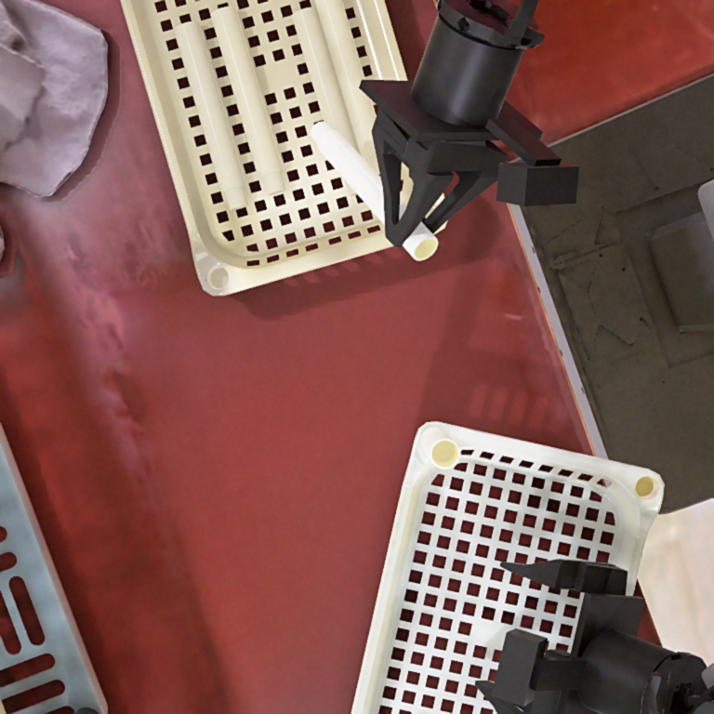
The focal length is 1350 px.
Q1. Checking: how far is the surface at [659, 328] from my camera right now?
Options: 111.9 inches | 60.6 inches
A1. 60.6 inches

Q2. Tell me the distance between the white tube seen at [359, 178] and the surface at [586, 330].
Options: 47.0 inches | 26.6 inches
A2. 26.6 inches

Q3. Depth of the white basket seen at [630, 501] from the viewer?
Options: 8.2 inches | 18.0 inches | 39.4 inches | 3.7 inches
A3. 39.4 inches

Q4. How far back from the lens is the white tube seen at [359, 178]?
Options: 36.2 inches | 18.2 inches | 9.2 inches | 4.6 inches
A4. 36.2 inches

Q5. How far away from the viewer does the surface at [483, 507] sit?
Options: 13.5 inches | 40.5 inches | 23.4 inches
A5. 40.5 inches

Q6. What's the depth of the grey shoe rack seen at [28, 548] in this frame?
Options: 39.4 inches | 74.5 inches
A6. 39.4 inches

